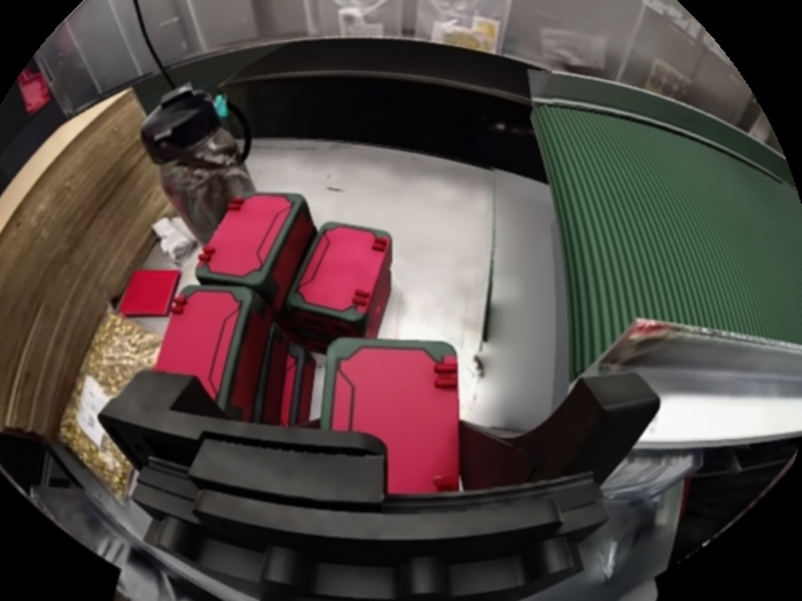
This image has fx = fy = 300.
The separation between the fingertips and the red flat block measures 39 cm.
